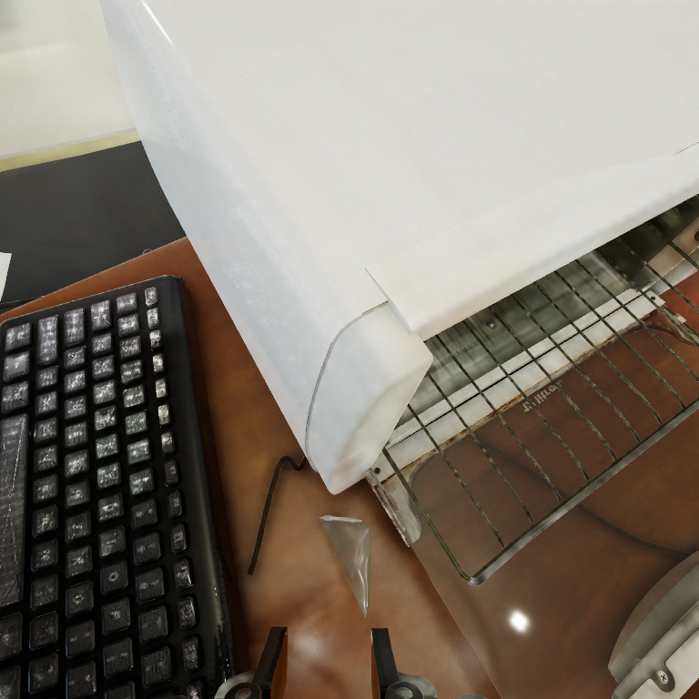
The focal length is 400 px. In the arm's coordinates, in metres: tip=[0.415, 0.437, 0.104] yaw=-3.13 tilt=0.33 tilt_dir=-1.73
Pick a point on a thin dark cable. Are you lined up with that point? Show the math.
Thin dark cable: pixel (255, 553)
Where the gripper would land: (327, 621)
Offset right in the picture ≈ -0.046 m
Offset up in the picture ≈ 0.036 m
Picture right, in the arm's axes = (cos(yaw), sin(yaw)) = (cos(-3.13), sin(-3.13)) = (-1.000, -0.012)
Picture up, in the arm's axes = (-sin(yaw), cos(yaw)) = (0.012, -1.000)
Move = offset right · picture right + offset up · picture up = -0.046 · (-1.000, -0.012) + 0.036 · (0.012, -1.000) = (0.046, -0.035) m
Goal = tip + move = (0.415, 0.437) + (0.046, -0.035) = (0.461, 0.402) m
Distance to move = √(0.046² + (-0.035)²) = 0.058 m
Lined up (within 0.02 m)? 0.058 ≥ 0.02, so no
